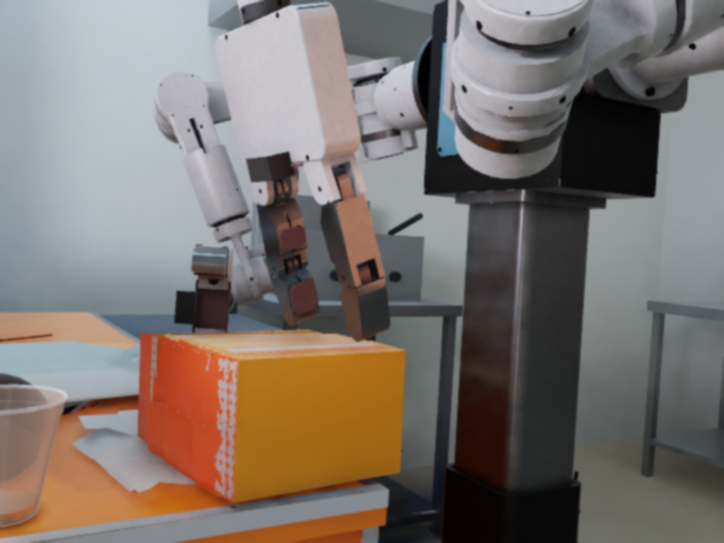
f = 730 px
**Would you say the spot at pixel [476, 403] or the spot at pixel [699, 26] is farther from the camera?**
Between the spot at pixel [476, 403] and the spot at pixel [699, 26], the object deeper in the scene is the spot at pixel [476, 403].

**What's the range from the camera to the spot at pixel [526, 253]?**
In camera coordinates, the spot at pixel [526, 253] has a depth of 932 millimeters.

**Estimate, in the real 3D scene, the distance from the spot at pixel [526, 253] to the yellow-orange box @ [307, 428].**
distance from the spot at pixel [526, 253] to the yellow-orange box @ [307, 428] is roughly 436 millimeters

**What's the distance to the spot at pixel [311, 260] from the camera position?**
The z-distance from the camera to the spot at pixel [311, 260] is 2458 millimeters.

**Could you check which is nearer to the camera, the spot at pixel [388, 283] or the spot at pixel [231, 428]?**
Checking the spot at pixel [388, 283] against the spot at pixel [231, 428], the one with less depth is the spot at pixel [231, 428].

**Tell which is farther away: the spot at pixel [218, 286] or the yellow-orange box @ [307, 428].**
Of the two, the spot at pixel [218, 286] and the yellow-orange box @ [307, 428], the farther is the spot at pixel [218, 286].

